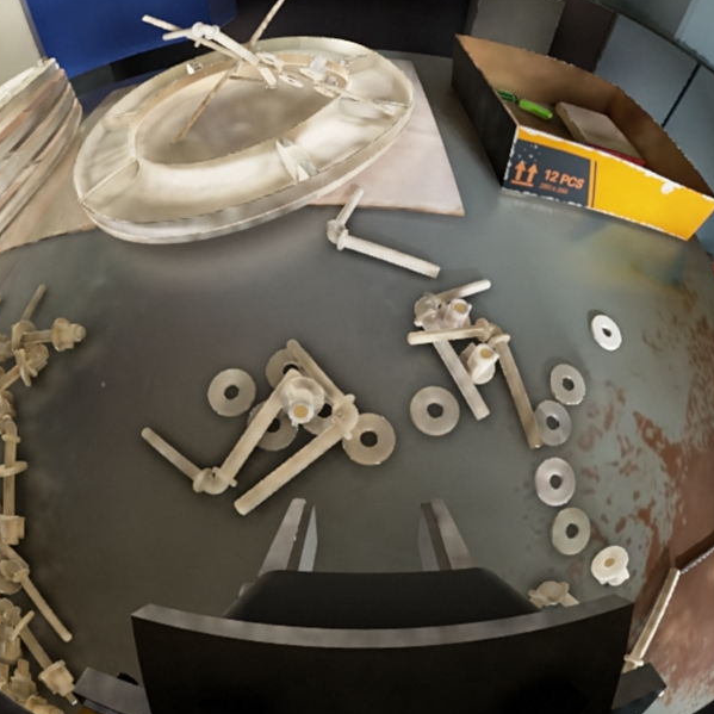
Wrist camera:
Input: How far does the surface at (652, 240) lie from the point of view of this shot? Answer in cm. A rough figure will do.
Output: 30 centimetres
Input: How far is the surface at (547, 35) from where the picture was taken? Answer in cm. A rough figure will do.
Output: 83 centimetres
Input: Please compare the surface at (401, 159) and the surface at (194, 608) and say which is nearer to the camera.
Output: The surface at (194, 608)
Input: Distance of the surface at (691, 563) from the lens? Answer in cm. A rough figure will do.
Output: 16 centimetres
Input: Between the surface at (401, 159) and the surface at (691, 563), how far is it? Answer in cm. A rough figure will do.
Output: 42 centimetres
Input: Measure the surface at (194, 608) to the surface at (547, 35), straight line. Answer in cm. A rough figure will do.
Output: 165 centimetres
